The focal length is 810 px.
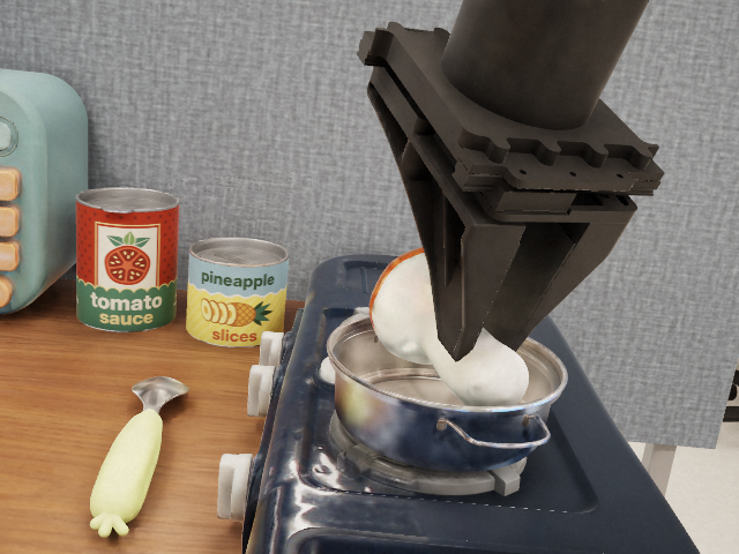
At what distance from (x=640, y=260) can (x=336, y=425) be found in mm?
375

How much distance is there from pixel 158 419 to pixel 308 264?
25.2 cm

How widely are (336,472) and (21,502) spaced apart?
0.457 ft

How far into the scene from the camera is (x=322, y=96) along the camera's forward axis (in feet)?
1.943

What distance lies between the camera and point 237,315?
20.45 inches

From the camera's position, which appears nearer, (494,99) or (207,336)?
(494,99)

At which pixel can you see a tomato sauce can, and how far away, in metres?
(120, 229), 0.509 metres

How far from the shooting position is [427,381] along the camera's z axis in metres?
0.380

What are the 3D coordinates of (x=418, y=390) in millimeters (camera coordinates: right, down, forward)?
(22, 52, 369)

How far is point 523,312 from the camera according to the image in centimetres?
30.7

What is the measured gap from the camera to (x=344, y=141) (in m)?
0.602

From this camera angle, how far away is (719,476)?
1.841 m

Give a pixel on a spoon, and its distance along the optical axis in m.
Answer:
(129,462), 0.352 m

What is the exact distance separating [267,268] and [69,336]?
133mm

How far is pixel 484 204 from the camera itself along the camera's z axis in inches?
10.40

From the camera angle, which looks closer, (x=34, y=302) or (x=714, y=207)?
(x=34, y=302)

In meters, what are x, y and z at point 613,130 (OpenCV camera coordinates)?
(0.086, -0.052, 0.287)

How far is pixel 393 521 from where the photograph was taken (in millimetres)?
279
